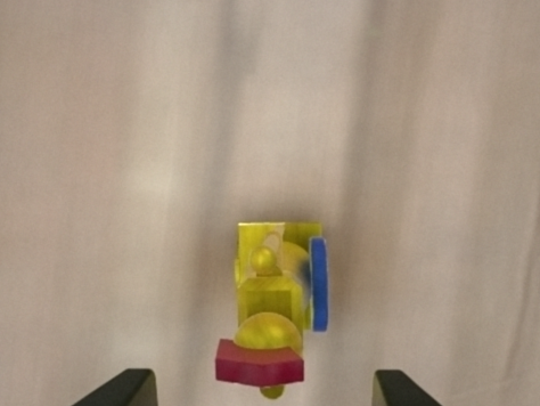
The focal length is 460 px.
Operator: Can you tell how far the spot at pixel (342, 149) is from the camera?
Robot: 6.2 in.
Operator: Taking depth into account, what's the distance between the spot at pixel (342, 149) and the statue located at (288, 291)?
Robot: 3.4 in.
Operator: From the camera's point of view, how much farther is the spot at pixel (108, 238) than the statue located at (288, 291)?
Robot: 3.2 in.
